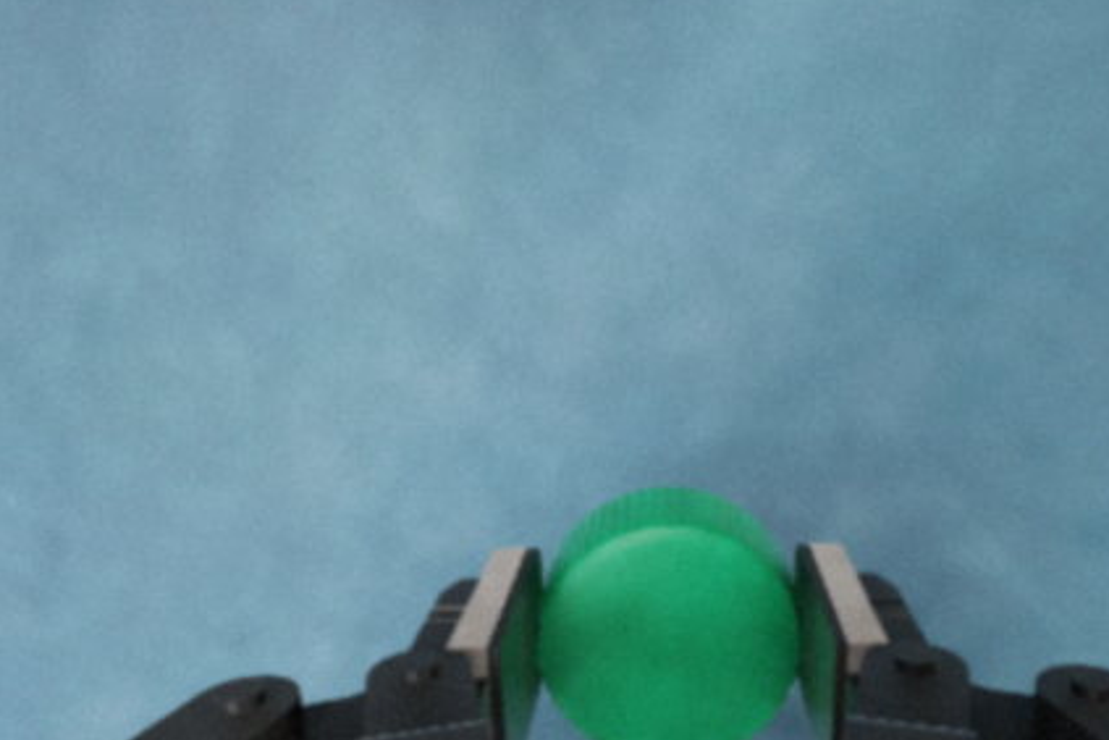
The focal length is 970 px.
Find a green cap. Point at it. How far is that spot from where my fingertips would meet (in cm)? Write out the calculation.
Where the fingertips would meet: at (668, 615), depth: about 15.3 cm
Green cap: at (622, 610), depth: about 14.4 cm
Ahead = object depth - fingertip depth = 14.4 - 15.3 = -0.9 cm
Right of the fingertips: about -0.7 cm
Down from the fingertips: about -0.2 cm
Straight-line distance = sqrt(ahead^2 + right^2 + down^2) = sqrt((-0.9)^2 + (-0.7)^2 + (-0.2)^2) = 1.2 cm
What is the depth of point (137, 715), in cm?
27.0
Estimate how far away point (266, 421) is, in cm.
24.4
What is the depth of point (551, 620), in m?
0.145
